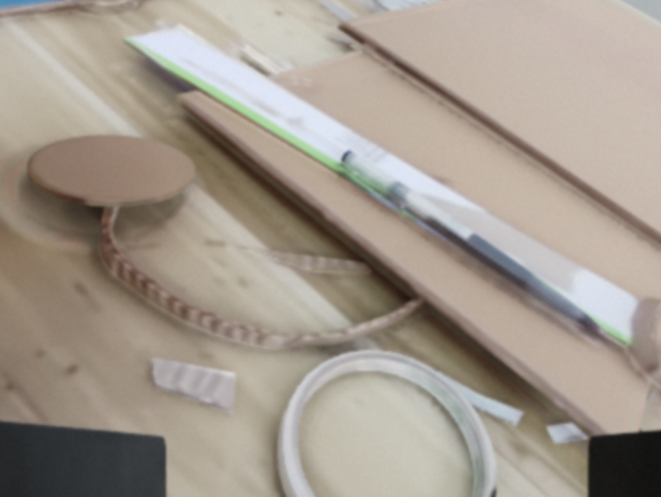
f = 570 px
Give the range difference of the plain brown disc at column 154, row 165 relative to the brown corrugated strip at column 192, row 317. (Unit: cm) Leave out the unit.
4.7

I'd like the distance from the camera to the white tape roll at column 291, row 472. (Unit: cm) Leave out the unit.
20.5

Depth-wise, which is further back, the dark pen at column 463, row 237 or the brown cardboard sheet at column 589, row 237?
brown cardboard sheet

